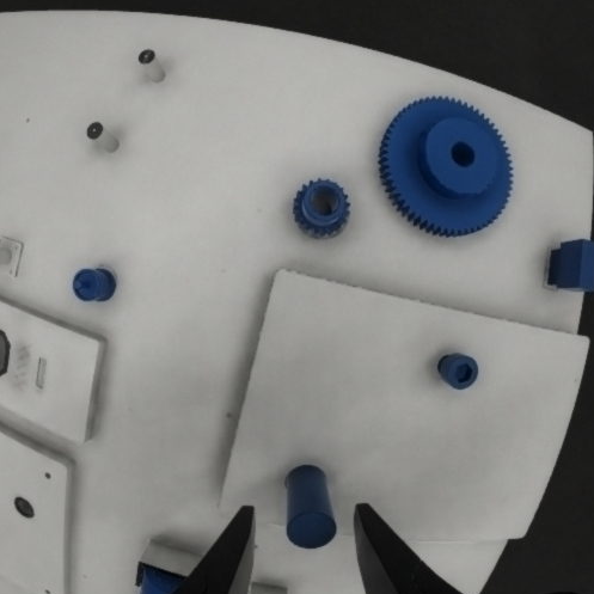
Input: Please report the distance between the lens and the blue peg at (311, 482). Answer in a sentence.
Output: The blue peg at (311, 482) is at a depth of 135 mm.
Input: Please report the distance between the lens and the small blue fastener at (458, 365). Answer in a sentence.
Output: The small blue fastener at (458, 365) is at a depth of 135 mm.
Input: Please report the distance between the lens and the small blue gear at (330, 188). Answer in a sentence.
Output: The small blue gear at (330, 188) is at a depth of 141 mm.
